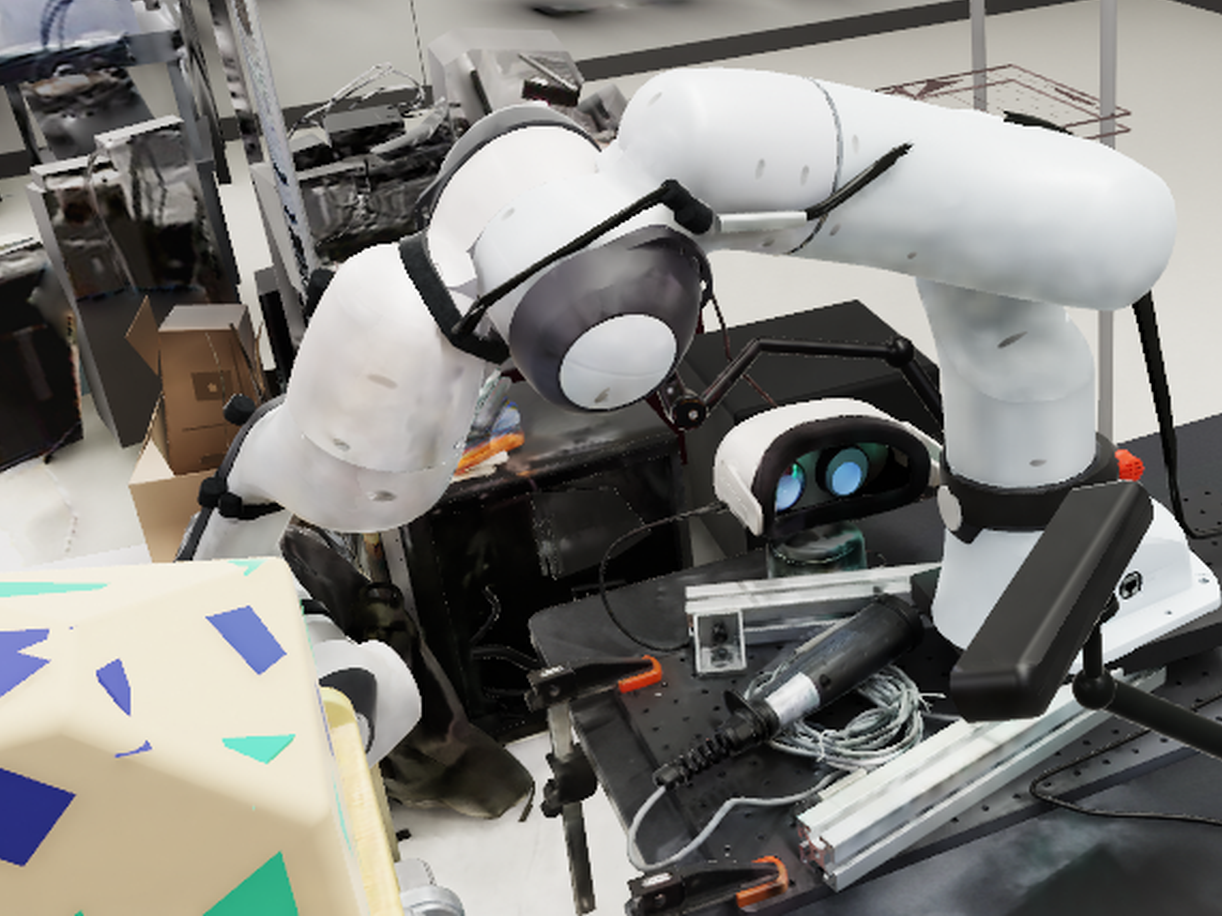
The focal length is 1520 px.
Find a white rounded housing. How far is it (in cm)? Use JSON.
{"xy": [797, 491], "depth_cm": 133.8}
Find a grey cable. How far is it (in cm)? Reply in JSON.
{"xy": [897, 683], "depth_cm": 116.2}
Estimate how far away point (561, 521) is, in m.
2.278
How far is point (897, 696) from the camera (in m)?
1.145
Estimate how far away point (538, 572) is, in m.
2.303
